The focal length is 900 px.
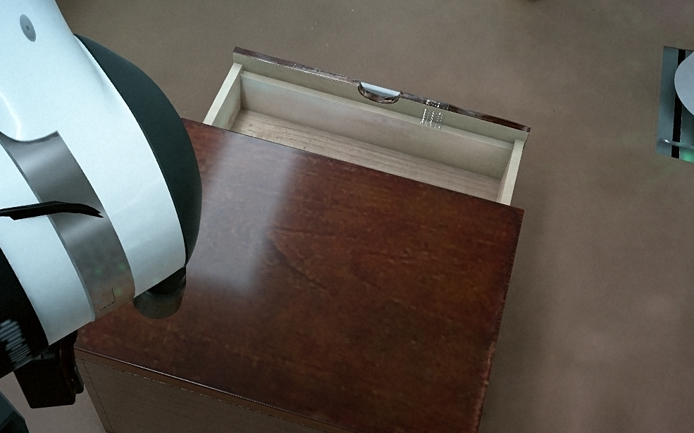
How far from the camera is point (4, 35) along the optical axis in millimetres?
341

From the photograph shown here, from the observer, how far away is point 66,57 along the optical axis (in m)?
0.35

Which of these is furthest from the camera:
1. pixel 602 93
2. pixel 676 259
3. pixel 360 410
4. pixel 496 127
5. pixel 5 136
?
pixel 602 93

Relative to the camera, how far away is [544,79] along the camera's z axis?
1.23 meters

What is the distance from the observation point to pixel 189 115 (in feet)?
3.79

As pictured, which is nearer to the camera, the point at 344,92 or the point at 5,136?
the point at 5,136

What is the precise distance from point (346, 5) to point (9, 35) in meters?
0.98

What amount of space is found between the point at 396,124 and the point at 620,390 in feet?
1.25

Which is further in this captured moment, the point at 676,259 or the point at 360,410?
the point at 676,259

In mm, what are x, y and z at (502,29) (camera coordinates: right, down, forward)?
(219, -264, 1278)

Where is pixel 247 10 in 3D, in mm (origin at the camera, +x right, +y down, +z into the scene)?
(-139, -288, 1264)

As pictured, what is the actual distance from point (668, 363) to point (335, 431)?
46.0 centimetres

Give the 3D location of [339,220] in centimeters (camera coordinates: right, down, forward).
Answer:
(-0.7, 0.4, 83.6)

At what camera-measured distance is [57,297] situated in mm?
342

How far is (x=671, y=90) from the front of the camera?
1.24 metres

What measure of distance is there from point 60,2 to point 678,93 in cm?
84.9

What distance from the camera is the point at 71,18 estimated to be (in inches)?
48.51

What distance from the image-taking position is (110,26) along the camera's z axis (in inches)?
48.40

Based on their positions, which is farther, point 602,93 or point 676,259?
point 602,93

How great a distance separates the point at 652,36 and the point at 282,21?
527 millimetres

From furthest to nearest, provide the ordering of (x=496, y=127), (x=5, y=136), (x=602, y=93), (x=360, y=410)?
(x=602, y=93), (x=496, y=127), (x=360, y=410), (x=5, y=136)

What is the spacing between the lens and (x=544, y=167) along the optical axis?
1.15 metres

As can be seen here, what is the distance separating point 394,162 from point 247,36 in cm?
35.7
